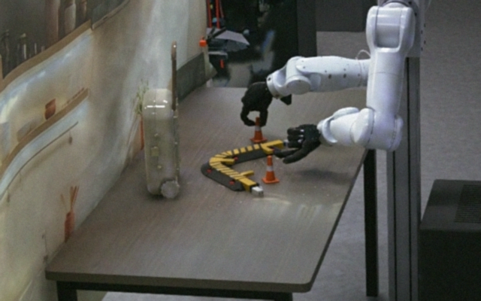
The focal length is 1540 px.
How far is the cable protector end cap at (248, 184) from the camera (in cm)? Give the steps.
Real size ~ 7.7 cm
Opposite edges: (232, 184), (259, 184)
Size in the image = 259 - 232 = 27 px
Distance from the camera = focal length * real size / size in the image = 1540 * 7.7 / 27 = 439.2 cm
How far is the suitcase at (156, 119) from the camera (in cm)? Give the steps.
Real size ~ 10.2 cm
Opposite edges: (142, 120), (178, 119)
Size in the image = sqrt((178 - 142)**2 + (120 - 119)**2) = 36 px
Distance from the camera = focal length * real size / size in the image = 1540 * 10.2 / 36 = 436.3 cm
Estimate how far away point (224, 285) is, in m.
3.867
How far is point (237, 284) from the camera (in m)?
3.858
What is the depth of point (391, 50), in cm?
408.0
